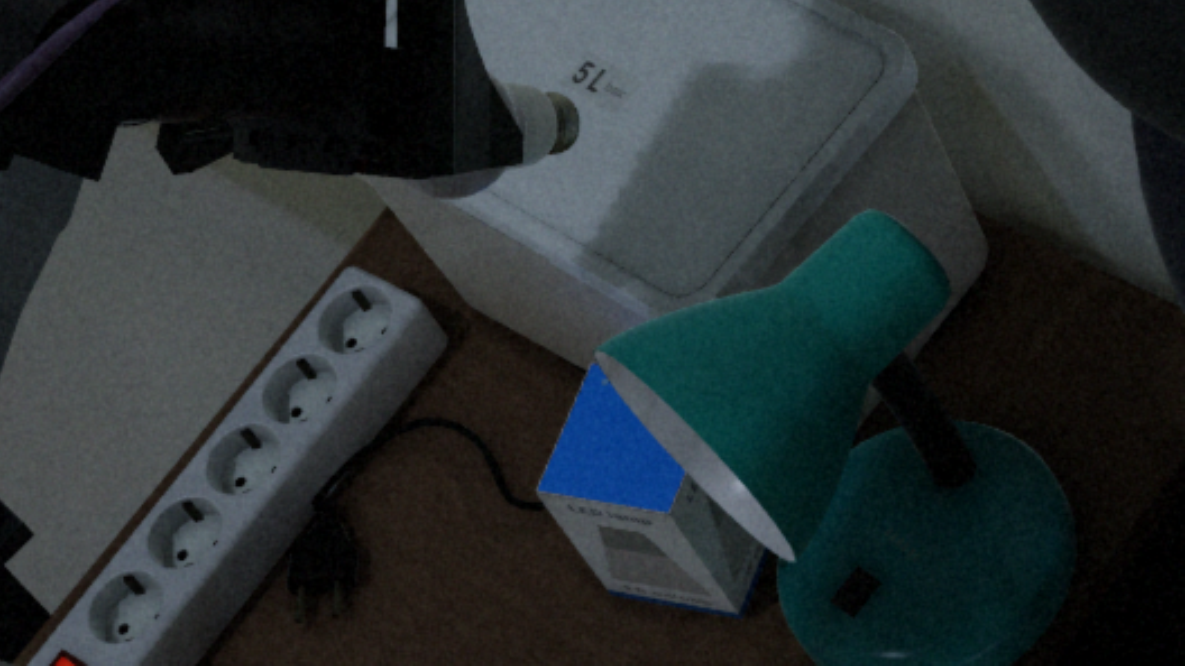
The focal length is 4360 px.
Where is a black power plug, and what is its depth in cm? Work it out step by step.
Pixel: (335, 570)
Opposite edges: (290, 560), (358, 560)
Span in the image = 358 - 290 = 68 px
Actual span: about 3.3 cm
Depth = focal length * actual span / span in the image = 4360 * 3.3 / 68 = 211.6 cm
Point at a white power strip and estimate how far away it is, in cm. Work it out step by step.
Pixel: (297, 445)
Opposite edges: (193, 458), (293, 538)
Span in the image = sqrt((293 - 193)^2 + (538 - 458)^2) = 128 px
Actual span: about 6.2 cm
Depth = focal length * actual span / span in the image = 4360 * 6.2 / 128 = 211.2 cm
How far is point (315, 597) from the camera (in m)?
2.055
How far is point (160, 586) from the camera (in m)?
2.063
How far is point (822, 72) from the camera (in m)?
1.897
